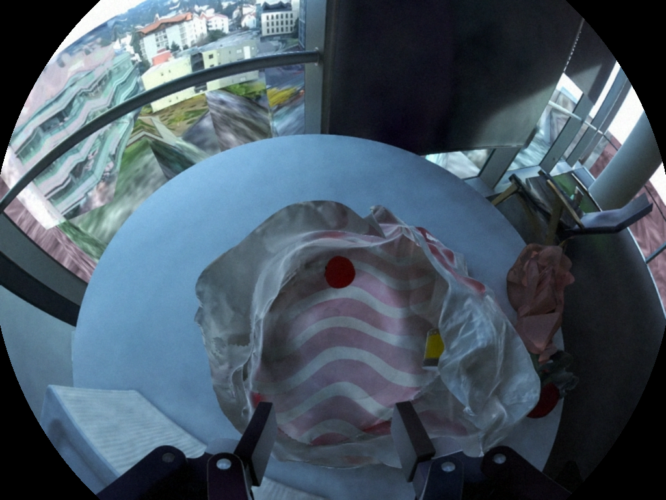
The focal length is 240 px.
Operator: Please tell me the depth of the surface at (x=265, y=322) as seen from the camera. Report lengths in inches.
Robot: 11.7 in
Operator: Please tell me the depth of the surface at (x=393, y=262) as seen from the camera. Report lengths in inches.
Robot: 14.5 in
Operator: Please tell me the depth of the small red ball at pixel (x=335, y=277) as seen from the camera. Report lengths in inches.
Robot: 12.1 in
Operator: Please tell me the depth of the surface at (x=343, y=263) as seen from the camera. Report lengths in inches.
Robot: 12.3 in
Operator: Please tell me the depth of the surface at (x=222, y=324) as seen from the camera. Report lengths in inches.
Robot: 6.7 in
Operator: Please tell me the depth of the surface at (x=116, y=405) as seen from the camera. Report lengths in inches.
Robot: 6.0 in
